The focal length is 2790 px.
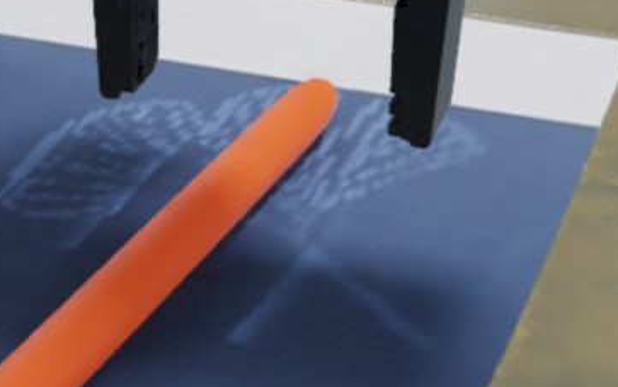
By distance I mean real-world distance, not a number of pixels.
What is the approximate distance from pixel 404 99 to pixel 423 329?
1.58 inches

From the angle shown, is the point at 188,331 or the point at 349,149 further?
the point at 349,149

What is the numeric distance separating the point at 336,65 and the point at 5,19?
7.2 cm

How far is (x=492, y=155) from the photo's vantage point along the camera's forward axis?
0.543 metres

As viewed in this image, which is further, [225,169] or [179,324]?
[225,169]

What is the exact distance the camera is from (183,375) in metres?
0.455

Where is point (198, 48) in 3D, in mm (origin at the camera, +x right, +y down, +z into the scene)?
(-23, -30, 586)

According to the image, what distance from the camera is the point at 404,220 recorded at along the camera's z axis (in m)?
0.514

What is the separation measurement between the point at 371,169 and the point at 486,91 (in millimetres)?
49

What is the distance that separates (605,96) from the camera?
57.4cm

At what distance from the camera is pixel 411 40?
45.8 centimetres

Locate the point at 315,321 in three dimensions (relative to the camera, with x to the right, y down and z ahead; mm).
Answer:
(1, 22, 475)

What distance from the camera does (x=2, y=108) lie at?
0.551 metres

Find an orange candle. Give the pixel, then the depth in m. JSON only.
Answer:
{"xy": [237, 186], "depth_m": 0.499}

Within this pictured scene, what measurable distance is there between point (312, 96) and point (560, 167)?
1.97 inches

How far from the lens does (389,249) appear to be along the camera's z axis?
1.649ft

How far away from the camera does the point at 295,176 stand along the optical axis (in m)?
0.529

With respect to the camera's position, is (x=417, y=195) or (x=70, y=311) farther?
(x=417, y=195)
